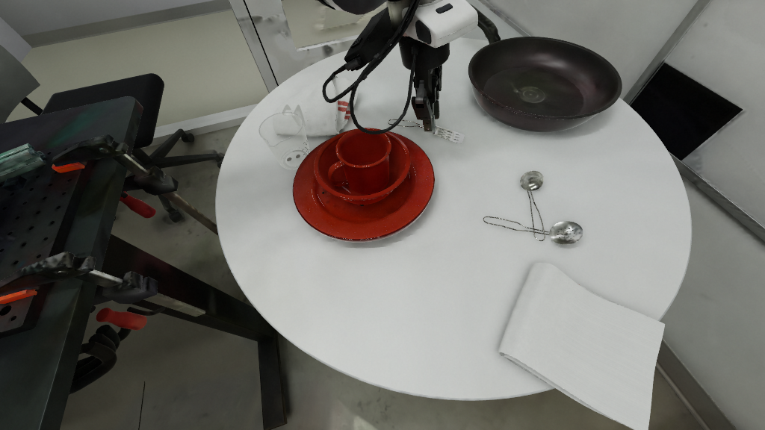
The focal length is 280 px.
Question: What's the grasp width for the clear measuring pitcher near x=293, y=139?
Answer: 0.08m

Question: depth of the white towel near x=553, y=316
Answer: 0.37m

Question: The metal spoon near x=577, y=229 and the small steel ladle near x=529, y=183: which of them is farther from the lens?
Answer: The small steel ladle

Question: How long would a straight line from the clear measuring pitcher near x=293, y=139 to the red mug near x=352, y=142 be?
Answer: 0.11m

